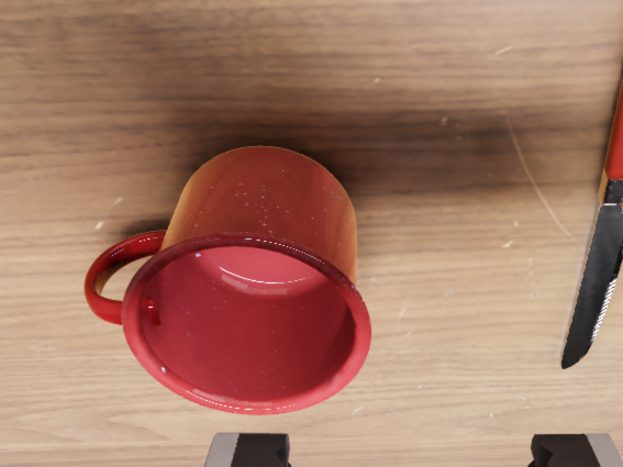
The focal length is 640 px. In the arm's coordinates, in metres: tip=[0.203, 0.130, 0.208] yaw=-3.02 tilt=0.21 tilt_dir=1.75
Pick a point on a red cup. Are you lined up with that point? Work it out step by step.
Red cup: pixel (252, 254)
Where the gripper would land: (382, 110)
Offset right in the picture ≈ -0.061 m
Offset up in the picture ≈ -0.072 m
Picture right, in the arm's axes = (cos(yaw), sin(yaw)) = (cos(-3.02), sin(-3.02)) = (-0.993, -0.121)
Picture up, in the arm's axes = (-sin(yaw), cos(yaw)) = (0.121, -0.993)
Move = offset right × picture right + offset up × picture up = -0.061 × (-0.993, -0.121) + (-0.072) × (0.121, -0.993) = (0.052, 0.079) m
Goal = tip + move = (0.203, 0.130) + (0.052, 0.079) = (0.255, 0.209) m
Length of the move = √(0.052² + 0.079²) = 0.095 m
Lined up (within 0.02 m)? 0.095 ≥ 0.02, so no
